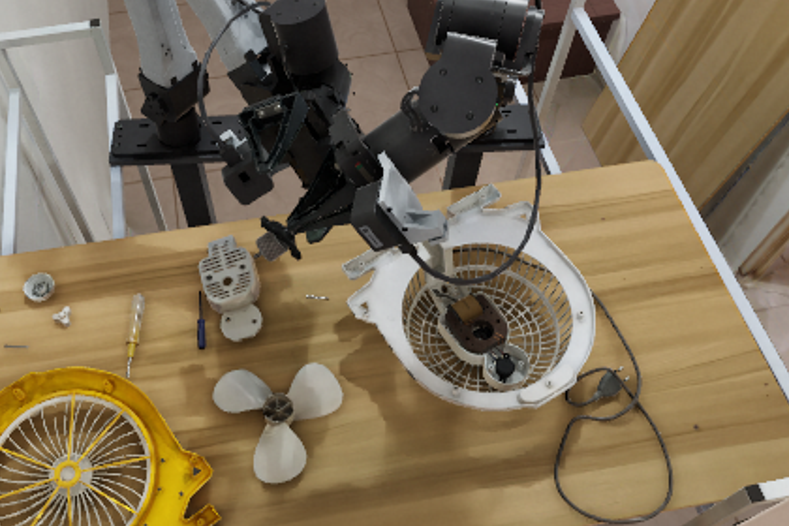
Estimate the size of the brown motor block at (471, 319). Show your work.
Real size ≈ 7.3 cm
Edge pixels: (458, 300), (493, 348)
Apparent size = √((493 - 458)² + (348 - 300)²) = 59 px
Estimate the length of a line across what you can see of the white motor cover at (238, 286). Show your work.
Real size ≈ 7.1 cm
Edge pixels: (206, 297), (259, 280)
Apparent size = √((259 - 206)² + (297 - 280)²) = 56 px
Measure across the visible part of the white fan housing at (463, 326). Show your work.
Real size ≈ 24.3 cm
Edge pixels: (389, 343), (591, 298)
Apparent size = √((591 - 389)² + (343 - 298)²) = 207 px
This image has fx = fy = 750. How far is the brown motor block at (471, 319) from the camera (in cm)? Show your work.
Distance from the camera = focal length × real size / apparent size = 750 × 7.3 / 59 = 92.8 cm
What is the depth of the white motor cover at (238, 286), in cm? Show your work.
Distance from the camera = focal length × real size / apparent size = 750 × 7.1 / 56 = 95.1 cm
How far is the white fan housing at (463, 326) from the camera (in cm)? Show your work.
Distance from the camera = focal length × real size / apparent size = 750 × 24.3 / 207 = 88.0 cm
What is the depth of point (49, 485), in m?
0.854
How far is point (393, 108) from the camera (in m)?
2.428
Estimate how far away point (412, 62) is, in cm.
253.8
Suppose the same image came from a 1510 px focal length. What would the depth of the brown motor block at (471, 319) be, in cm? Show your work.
Distance from the camera = focal length × real size / apparent size = 1510 × 7.3 / 59 = 186.8 cm
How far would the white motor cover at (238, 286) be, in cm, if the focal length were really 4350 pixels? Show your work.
Distance from the camera = focal length × real size / apparent size = 4350 × 7.1 / 56 = 551.5 cm
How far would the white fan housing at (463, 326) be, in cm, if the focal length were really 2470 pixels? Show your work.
Distance from the camera = focal length × real size / apparent size = 2470 × 24.3 / 207 = 290.0 cm
